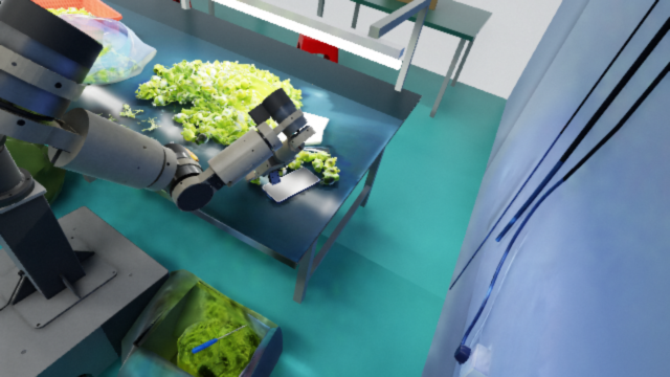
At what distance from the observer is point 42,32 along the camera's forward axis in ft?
1.389

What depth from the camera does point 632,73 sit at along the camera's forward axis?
2.616 ft

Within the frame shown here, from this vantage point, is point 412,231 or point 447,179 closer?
point 412,231

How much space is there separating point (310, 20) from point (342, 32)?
0.357 feet

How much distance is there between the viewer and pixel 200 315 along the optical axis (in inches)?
49.15

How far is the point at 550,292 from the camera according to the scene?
0.689 meters

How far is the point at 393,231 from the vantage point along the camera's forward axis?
200.0 centimetres

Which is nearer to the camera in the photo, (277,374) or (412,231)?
(277,374)

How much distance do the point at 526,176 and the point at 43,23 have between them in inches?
55.67

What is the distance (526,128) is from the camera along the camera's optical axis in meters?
1.809

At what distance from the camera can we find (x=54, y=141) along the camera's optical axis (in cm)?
49.5

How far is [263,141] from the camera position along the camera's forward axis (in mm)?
698

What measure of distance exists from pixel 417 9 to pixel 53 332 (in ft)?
5.203

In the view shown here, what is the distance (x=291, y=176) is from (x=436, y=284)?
1105mm

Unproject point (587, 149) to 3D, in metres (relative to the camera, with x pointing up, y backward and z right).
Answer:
(0.096, -0.855, 0.620)

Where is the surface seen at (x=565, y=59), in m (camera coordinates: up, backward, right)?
(0.616, -1.659, 1.099)

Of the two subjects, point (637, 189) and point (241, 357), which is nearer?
point (637, 189)

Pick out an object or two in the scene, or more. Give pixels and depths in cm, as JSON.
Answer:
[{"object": "mobile phone", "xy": [296, 182], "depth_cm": 104.4}]
